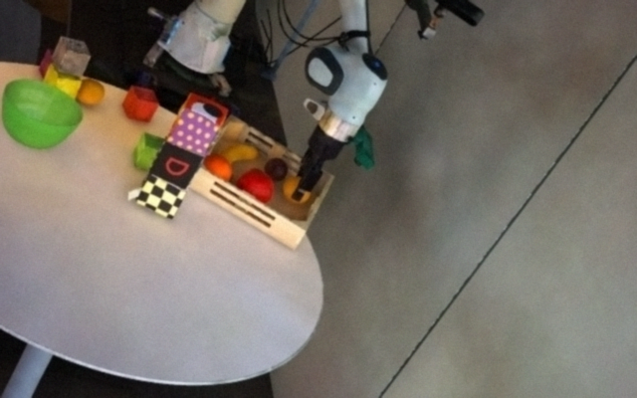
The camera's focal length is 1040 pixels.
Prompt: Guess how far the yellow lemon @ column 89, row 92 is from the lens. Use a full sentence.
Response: The yellow lemon @ column 89, row 92 has a depth from the camera of 2.21 m.

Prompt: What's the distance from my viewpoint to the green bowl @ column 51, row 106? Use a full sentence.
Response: Seen from the camera, the green bowl @ column 51, row 106 lies at a depth of 2.06 m.

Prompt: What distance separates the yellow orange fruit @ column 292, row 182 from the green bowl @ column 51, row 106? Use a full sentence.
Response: In the real scene, the yellow orange fruit @ column 292, row 182 and the green bowl @ column 51, row 106 are separated by 0.55 m, point to point.

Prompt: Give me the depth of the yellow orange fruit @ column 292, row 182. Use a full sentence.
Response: The yellow orange fruit @ column 292, row 182 appears at a camera distance of 2.30 m.

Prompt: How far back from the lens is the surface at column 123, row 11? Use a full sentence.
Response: In camera coordinates, the surface at column 123, row 11 has a depth of 2.76 m.

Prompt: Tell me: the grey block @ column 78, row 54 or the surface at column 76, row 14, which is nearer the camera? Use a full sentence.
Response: In the depth comparison of the grey block @ column 78, row 54 and the surface at column 76, row 14, the closer one is the grey block @ column 78, row 54.

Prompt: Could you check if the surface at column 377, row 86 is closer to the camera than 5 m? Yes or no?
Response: yes

